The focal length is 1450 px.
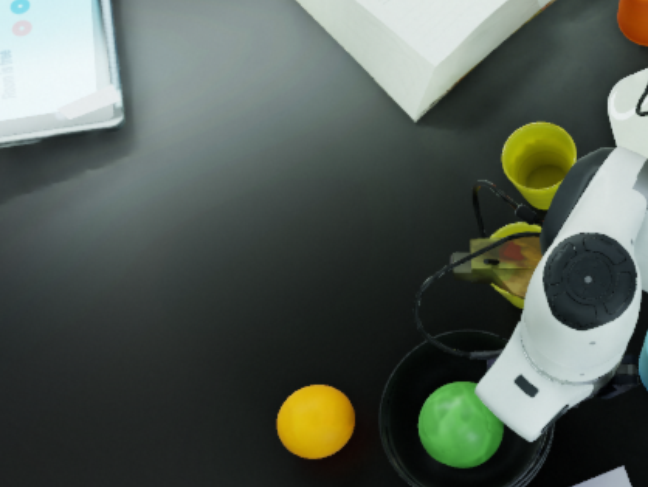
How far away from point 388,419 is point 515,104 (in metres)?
0.393

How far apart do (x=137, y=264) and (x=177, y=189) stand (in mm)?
95

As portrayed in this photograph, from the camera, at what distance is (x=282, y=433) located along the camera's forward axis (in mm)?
1486

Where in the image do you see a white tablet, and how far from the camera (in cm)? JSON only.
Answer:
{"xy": [53, 47], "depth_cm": 173.3}

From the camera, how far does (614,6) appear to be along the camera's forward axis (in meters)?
1.613

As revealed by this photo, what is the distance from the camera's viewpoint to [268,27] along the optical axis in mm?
1720

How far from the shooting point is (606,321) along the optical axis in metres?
1.036

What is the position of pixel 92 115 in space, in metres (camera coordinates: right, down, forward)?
(-0.262, -0.147, 1.692)

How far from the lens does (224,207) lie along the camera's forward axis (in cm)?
165.0

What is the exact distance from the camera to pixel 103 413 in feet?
5.248

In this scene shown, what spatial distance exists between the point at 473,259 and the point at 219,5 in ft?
2.119

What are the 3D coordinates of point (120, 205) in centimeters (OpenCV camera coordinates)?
(-22.8, -4.4, 168.5)

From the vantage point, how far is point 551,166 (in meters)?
1.561

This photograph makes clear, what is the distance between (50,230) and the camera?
1.696 metres

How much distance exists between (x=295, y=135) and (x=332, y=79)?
3.10 inches
